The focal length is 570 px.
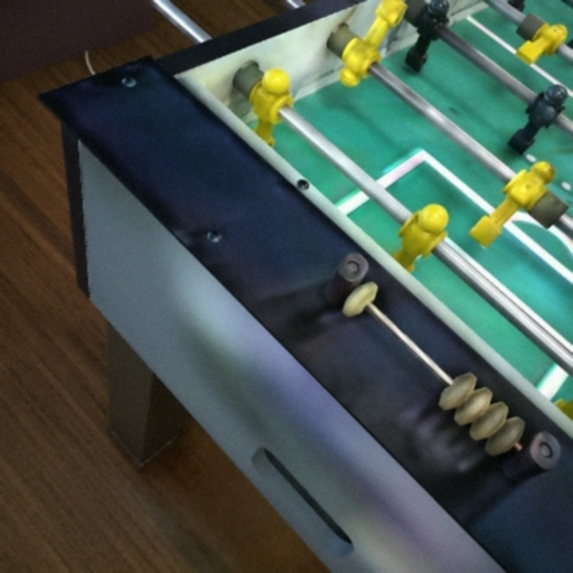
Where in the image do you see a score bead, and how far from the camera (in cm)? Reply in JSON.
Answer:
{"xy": [456, 394], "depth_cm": 36.8}

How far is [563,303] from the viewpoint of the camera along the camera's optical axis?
0.637 m

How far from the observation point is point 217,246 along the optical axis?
42.4 cm

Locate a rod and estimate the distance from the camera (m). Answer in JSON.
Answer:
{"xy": [556, 38], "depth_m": 0.778}

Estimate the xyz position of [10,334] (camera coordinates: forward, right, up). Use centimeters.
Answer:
(123.7, -59.5, -10.3)

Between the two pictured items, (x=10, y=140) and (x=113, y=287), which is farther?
(x=10, y=140)

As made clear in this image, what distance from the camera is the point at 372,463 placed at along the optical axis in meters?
0.422

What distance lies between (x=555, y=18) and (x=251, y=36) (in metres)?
0.703

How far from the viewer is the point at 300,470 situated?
520 millimetres

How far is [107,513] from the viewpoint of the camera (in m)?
1.095

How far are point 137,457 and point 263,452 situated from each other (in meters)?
0.578

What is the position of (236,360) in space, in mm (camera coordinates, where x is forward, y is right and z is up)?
(494, -43, -64)

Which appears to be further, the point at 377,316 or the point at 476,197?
the point at 476,197

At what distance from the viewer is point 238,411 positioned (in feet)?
1.804

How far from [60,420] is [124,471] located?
0.169 m

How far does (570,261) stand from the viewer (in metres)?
0.678

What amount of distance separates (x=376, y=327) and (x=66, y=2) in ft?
5.187

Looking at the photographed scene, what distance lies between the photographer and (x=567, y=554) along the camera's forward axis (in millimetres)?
362

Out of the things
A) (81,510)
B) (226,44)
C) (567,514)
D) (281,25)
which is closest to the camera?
(567,514)
